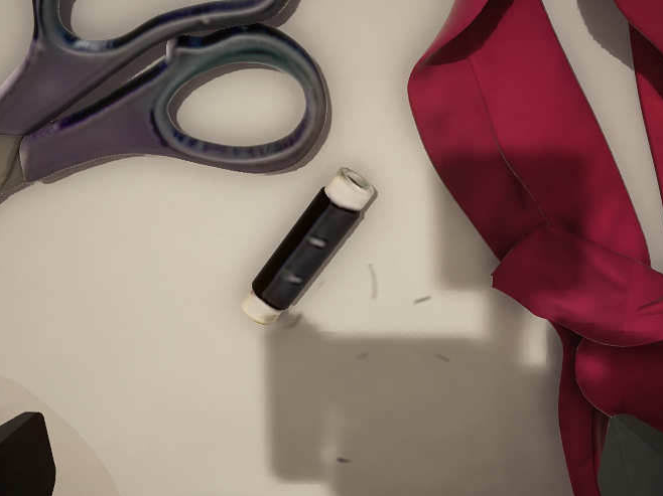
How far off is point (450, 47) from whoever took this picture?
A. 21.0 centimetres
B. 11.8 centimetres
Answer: A.
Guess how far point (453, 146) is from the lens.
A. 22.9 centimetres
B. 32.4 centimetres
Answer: A.
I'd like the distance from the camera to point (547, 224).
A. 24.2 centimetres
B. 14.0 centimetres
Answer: A.
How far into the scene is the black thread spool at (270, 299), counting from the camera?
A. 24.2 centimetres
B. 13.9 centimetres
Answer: A.
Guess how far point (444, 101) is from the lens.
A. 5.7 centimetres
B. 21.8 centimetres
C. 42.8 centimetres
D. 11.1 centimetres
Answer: B.
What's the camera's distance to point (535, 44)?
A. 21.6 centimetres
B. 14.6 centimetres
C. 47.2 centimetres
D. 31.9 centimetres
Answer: A.
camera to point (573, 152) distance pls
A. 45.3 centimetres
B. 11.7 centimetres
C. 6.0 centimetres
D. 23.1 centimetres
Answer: D.
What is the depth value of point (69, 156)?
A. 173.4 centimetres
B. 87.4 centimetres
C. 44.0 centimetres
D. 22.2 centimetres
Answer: D.
